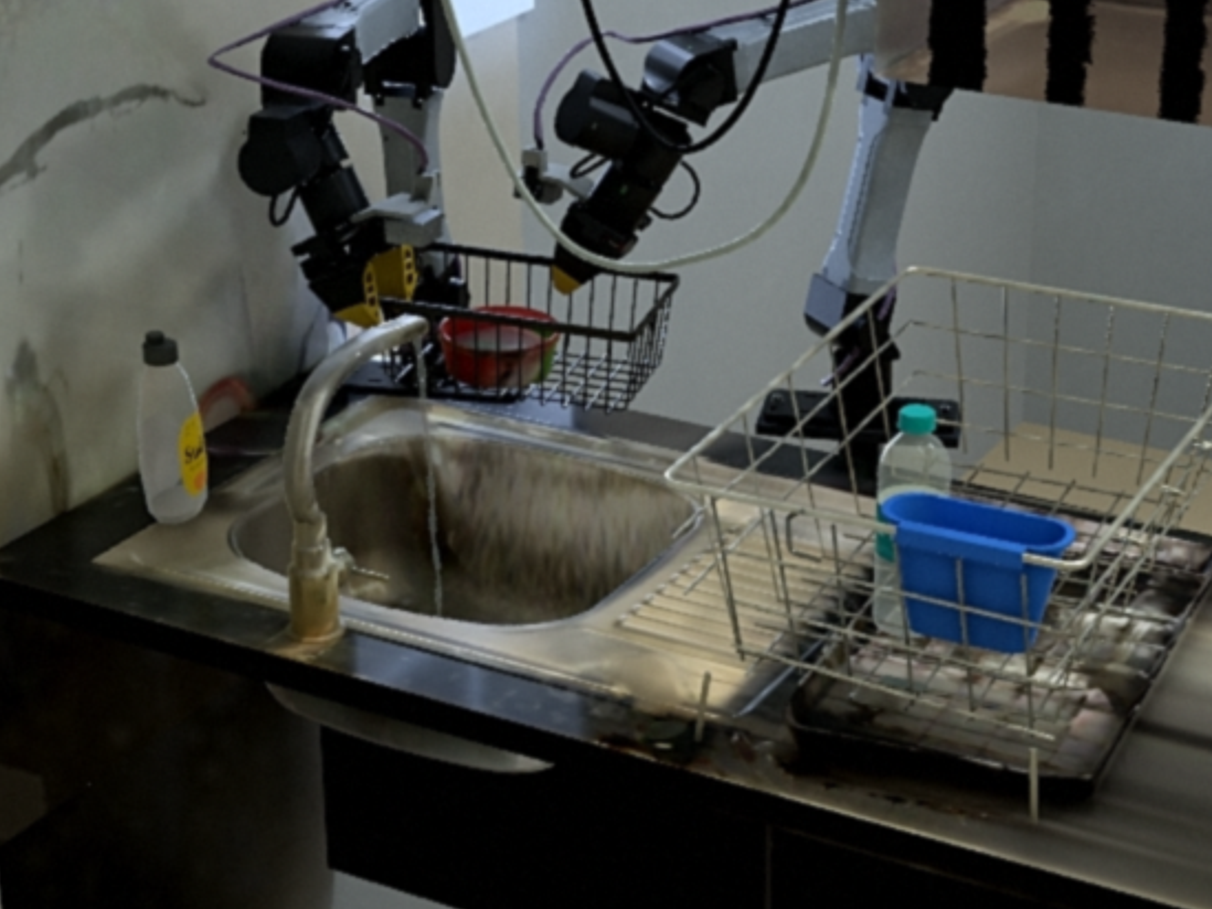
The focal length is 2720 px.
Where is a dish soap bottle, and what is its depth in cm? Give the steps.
Pixel: (168, 446)
Edge pixels: (165, 366), (177, 522)
Apparent size = √((177 − 165)² + (522 − 366)²) = 156 px
True size ≈ 15.5 cm
Distance from the camera = focal length × true size / apparent size = 2720 × 15.5 / 156 = 270.3 cm
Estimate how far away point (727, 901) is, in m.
2.864
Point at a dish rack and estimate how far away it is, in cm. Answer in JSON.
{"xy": [868, 715], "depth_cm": 221.6}
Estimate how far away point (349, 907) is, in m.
3.193
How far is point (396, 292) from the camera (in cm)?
253.7
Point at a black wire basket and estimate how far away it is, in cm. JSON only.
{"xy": [590, 329], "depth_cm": 247.7}
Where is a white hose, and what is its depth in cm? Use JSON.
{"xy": [621, 268], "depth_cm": 206.9}
